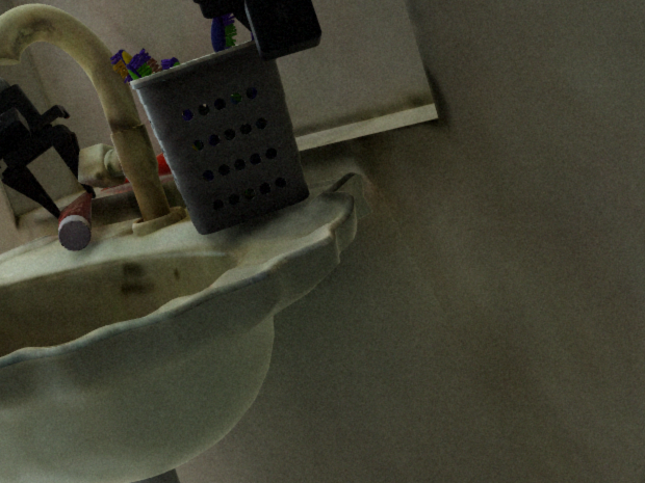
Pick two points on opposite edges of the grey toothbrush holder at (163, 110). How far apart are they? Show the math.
Physical span ≈ 13.2 cm
Edge pixels: (198, 58), (254, 217)
Apparent span = √((254 − 198)² + (217 − 58)²) = 169 px
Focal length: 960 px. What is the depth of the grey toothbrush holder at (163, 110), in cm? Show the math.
Distance from the camera = focal length × physical span / apparent span = 960 × 13.2 / 169 = 75.0 cm
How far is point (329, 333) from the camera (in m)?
0.899
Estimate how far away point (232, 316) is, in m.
0.597
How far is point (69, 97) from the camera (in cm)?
116.9
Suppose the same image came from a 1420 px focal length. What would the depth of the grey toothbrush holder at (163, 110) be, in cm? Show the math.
Distance from the camera = focal length × physical span / apparent span = 1420 × 13.2 / 169 = 110.9 cm
